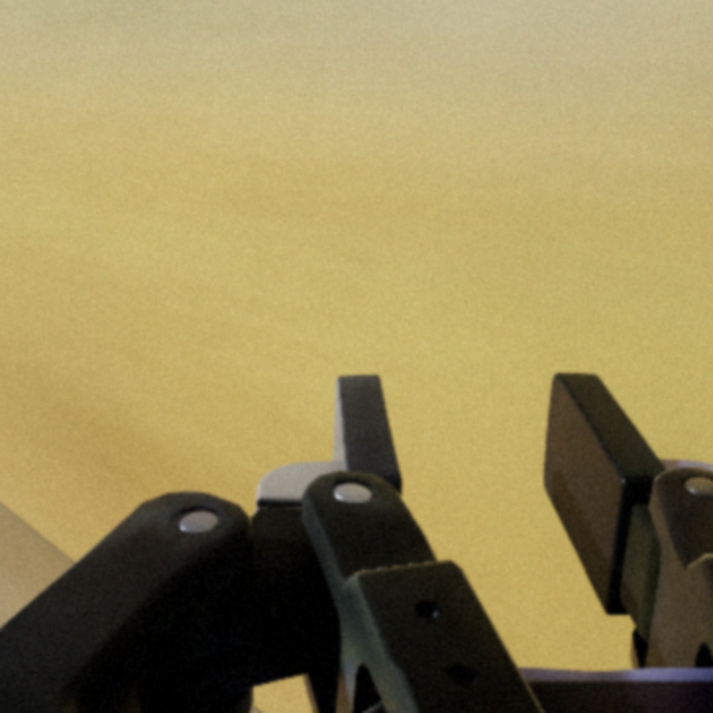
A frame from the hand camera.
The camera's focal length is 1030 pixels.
> Give me the depth of point [236, 97]. Use a full sentence.
Relative to the camera, point [236, 97] sits at a depth of 381 mm.
> Find the depth of point [254, 332]. Use a full sentence.
The camera sees point [254, 332] at a depth of 374 mm.
> Tell me the distance between point [254, 332] and point [708, 52]. Use a full sentence.
Point [254, 332] and point [708, 52] sit about 188 mm from each other.
> How far does point [336, 268] lie from the point of view of this shot? Use a full sentence.
From where the picture was taken, point [336, 268] is about 341 mm away.
> Tell me the depth offset from point [708, 52] to point [476, 350]. Use a full sentence.
Point [476, 350] sits deeper in the scene than point [708, 52], by 53 mm.
> How far does point [197, 50] lie from the point of view of this shot? Use a full sentence.
The distance from the camera to point [197, 50] is 400 mm.
